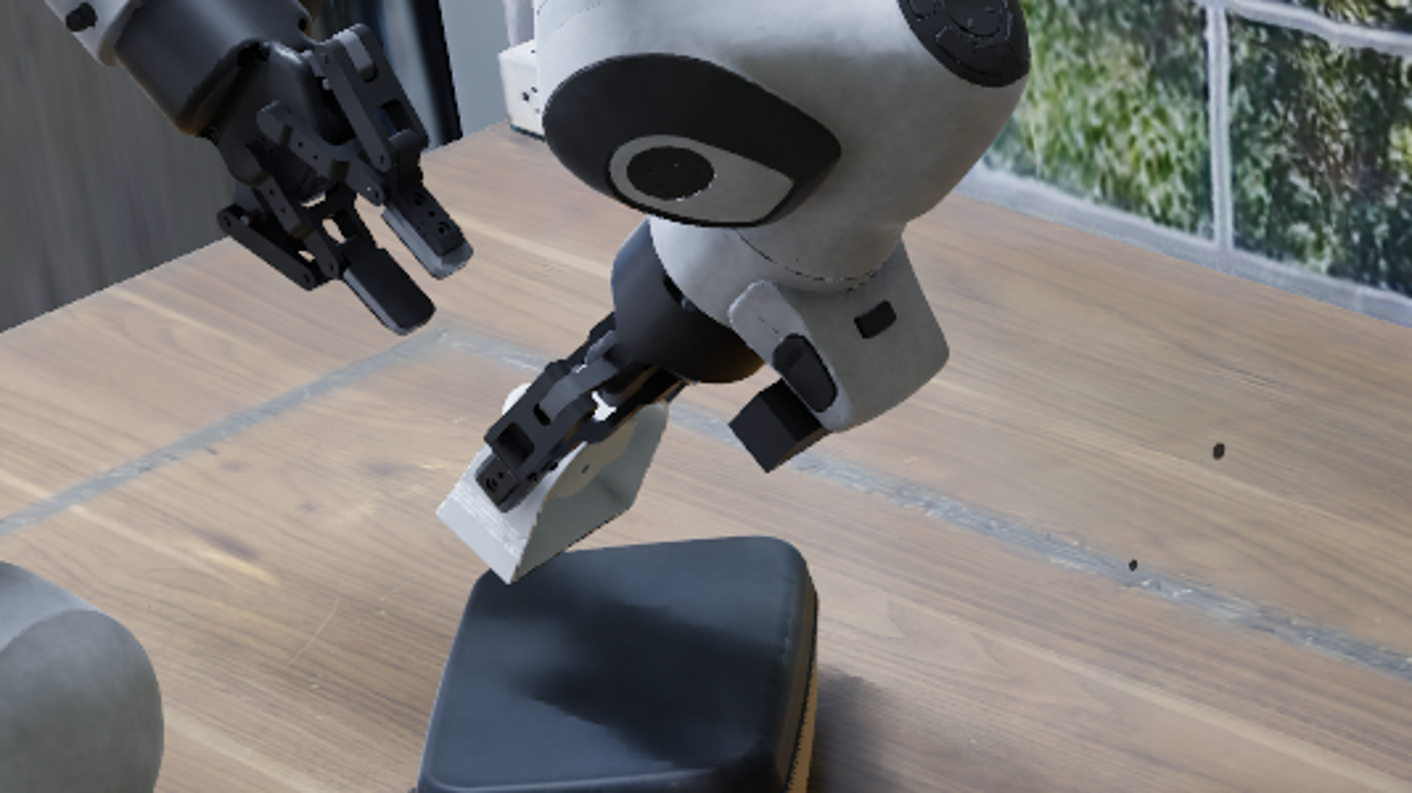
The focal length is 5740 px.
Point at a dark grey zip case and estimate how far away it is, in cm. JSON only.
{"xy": [657, 770], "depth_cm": 234.9}
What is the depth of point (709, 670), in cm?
242.3
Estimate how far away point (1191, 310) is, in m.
2.869
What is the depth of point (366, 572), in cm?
274.8
